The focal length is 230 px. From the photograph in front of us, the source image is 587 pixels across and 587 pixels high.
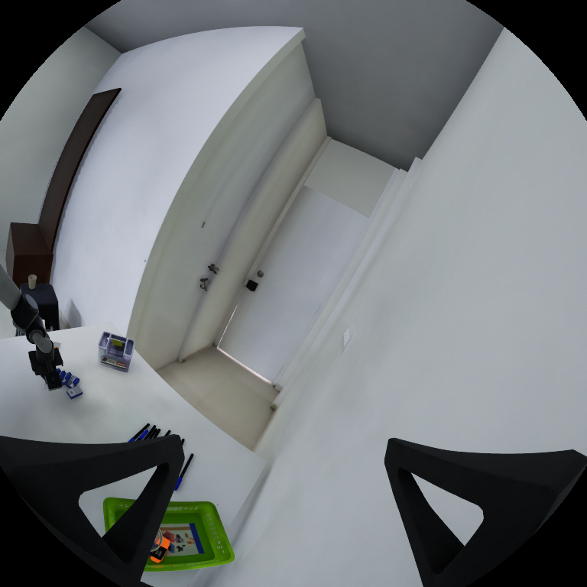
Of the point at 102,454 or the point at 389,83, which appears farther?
the point at 389,83

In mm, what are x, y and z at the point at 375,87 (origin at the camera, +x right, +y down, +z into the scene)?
(575, -1442, 1121)

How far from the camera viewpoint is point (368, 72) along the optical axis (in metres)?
1.003

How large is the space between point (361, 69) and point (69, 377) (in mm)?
2174

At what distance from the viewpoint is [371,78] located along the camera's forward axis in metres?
1.046

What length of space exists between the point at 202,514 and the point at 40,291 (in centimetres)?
169.5

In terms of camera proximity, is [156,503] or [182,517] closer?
[156,503]

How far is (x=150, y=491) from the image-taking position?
0.054 meters

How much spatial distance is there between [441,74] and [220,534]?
2.063m

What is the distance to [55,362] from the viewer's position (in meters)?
0.369

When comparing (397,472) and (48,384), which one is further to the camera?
(48,384)

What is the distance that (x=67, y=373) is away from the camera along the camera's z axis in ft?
1.546

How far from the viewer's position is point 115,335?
0.696 m

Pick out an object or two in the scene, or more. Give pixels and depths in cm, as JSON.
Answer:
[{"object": "gray organizer", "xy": [118, 351], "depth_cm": 69.7}]

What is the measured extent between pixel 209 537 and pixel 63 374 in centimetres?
63.6

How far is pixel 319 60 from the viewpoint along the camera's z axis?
1.072 m

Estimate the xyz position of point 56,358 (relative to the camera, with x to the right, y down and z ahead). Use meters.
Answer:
(-0.639, 0.174, 0.381)

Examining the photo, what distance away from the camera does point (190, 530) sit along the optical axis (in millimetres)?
319
